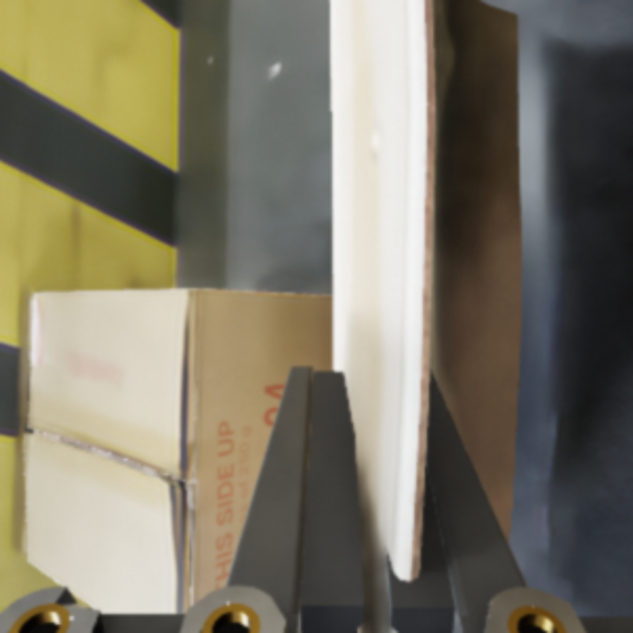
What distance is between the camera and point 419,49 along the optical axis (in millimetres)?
78

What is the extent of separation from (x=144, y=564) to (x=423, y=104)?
1.709ft

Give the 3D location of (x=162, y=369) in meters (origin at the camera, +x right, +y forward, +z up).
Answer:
(-0.123, 0.507, -0.041)

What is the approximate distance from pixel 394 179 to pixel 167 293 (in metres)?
0.441

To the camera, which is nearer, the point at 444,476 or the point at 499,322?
the point at 444,476

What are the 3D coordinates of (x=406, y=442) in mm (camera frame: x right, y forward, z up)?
(11, 77, -16)

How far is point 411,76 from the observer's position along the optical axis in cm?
7.9

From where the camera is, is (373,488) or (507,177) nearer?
(373,488)

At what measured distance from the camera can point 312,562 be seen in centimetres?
8.0

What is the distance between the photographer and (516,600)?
67 millimetres

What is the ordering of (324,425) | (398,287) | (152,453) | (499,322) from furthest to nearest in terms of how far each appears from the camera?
(152,453)
(499,322)
(324,425)
(398,287)

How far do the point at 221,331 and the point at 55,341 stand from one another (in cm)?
23.9

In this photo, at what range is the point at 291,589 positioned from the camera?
0.246 feet

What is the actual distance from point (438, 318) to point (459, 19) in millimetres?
224

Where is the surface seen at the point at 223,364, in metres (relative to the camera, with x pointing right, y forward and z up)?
(-0.073, 0.504, -0.038)

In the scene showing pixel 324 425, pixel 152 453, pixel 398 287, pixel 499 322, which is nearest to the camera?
pixel 398 287

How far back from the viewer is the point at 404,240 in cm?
8.0

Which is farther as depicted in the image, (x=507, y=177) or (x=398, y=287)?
(x=507, y=177)

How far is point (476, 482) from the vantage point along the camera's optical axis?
9.1 cm

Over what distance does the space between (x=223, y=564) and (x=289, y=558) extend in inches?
18.39

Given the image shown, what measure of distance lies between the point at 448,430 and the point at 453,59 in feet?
1.320

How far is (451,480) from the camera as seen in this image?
92mm

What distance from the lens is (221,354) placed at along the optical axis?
0.502 meters
